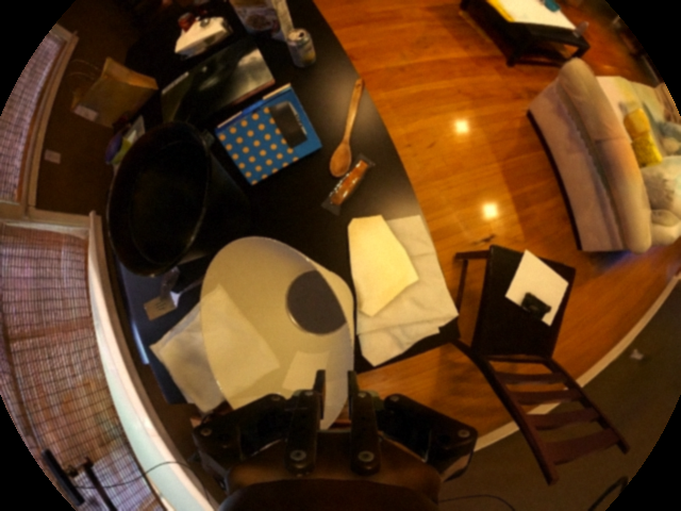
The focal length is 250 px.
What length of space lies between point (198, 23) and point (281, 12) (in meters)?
0.416

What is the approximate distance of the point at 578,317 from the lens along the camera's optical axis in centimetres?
118.8

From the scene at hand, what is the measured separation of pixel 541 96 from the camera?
99.7cm

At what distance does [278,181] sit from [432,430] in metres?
0.602

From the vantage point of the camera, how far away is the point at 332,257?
582 millimetres

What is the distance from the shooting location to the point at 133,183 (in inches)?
15.55

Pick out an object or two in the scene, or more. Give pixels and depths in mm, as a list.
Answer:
- brown paper bag (113, 98): 502 mm
- black bin (169, 216): 511 mm
- white paper (526, 281): 806 mm
- blue box (271, 124): 491 mm
- dark brown chair (507, 343): 811 mm
- black laptop (237, 73): 588 mm

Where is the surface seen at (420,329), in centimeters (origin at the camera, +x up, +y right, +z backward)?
(-17.0, 18.4, -54.5)

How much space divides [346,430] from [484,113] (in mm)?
1789

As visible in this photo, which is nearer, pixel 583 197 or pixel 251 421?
pixel 251 421

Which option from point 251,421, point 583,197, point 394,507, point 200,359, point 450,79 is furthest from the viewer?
point 450,79

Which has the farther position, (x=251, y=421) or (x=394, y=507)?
(x=251, y=421)

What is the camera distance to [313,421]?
3.85 inches

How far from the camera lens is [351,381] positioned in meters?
0.154

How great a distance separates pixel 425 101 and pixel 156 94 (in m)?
1.424

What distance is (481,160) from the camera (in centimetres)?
127.0

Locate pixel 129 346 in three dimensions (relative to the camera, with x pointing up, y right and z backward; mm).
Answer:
(-522, -1213, -1032)

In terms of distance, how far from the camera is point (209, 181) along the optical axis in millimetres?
322
